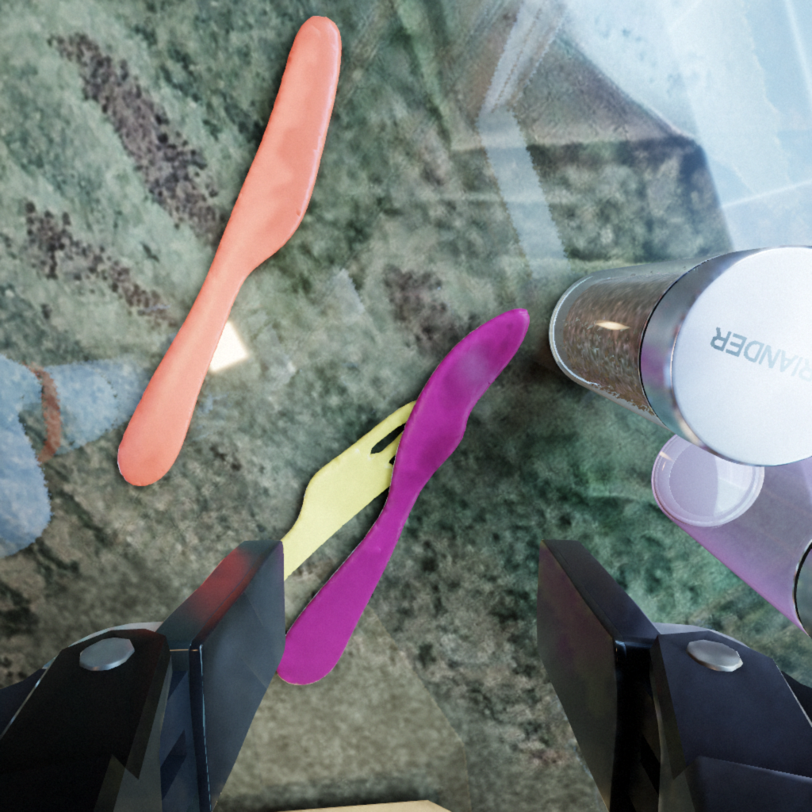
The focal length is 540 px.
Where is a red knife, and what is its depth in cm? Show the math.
Pixel: (298, 117)
Endpoints: (144, 486), (339, 33)
Size in pixels = √((339 - 144)² + (486 - 33)²) = 493 px
Actual size ≈ 17.0 cm
Distance from the camera = focal length × actual size / size in pixels = 540 × 17.0 / 493 = 18.6 cm
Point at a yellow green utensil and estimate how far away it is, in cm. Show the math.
Pixel: (365, 470)
Endpoints: (326, 464), (364, 506)
Size in pixels = √((364 - 326)² + (506 - 464)²) = 57 px
Actual size ≈ 2.2 cm
Distance from the camera = focal length × actual size / size in pixels = 540 × 2.2 / 57 = 20.8 cm
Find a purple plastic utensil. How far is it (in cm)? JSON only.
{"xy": [484, 354], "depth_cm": 18.9}
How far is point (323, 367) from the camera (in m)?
0.20
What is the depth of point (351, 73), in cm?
17.7
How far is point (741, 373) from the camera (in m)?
0.10
